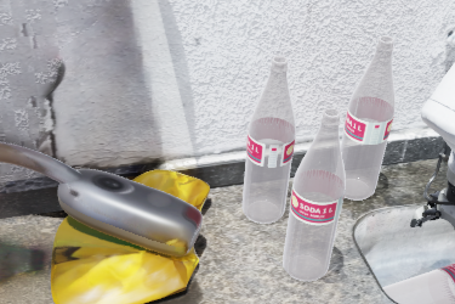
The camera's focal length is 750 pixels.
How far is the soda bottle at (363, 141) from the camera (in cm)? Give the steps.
Real size: about 31.6 cm
Endpoints: (349, 199), (389, 36)
Size in the image = sqrt((389 - 349)^2 + (199 - 36)^2) = 168 px
Depth = focal length * real size / size in the image = 750 * 31.6 / 168 = 141.1 cm
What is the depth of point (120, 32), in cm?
123.1
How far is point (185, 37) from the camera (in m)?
1.264
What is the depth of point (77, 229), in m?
1.369
